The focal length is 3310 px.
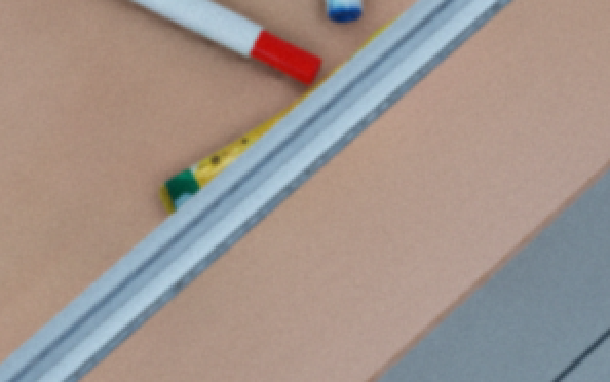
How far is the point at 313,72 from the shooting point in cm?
166.8

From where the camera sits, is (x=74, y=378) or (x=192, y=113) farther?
(x=192, y=113)

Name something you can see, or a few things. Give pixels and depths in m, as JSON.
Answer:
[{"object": "red capped pen", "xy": [202, 21], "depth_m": 1.672}]

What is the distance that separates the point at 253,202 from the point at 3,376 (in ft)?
0.36

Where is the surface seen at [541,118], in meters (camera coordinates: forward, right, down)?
(1.686, 0.120, -0.037)

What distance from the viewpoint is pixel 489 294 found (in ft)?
7.93

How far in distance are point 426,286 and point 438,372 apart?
74.8cm

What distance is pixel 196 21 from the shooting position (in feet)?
5.49

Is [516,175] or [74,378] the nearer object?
[74,378]

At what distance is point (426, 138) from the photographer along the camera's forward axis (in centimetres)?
167.8

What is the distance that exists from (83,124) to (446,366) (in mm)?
778

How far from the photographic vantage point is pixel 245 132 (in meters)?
1.67

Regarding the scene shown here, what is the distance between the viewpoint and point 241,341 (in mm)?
1640

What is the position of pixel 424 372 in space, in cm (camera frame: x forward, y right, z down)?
(239.7, 8.6, 13.1)

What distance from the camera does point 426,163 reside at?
1.67m

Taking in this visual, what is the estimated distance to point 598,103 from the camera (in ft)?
5.54

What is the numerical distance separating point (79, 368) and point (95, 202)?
496 mm
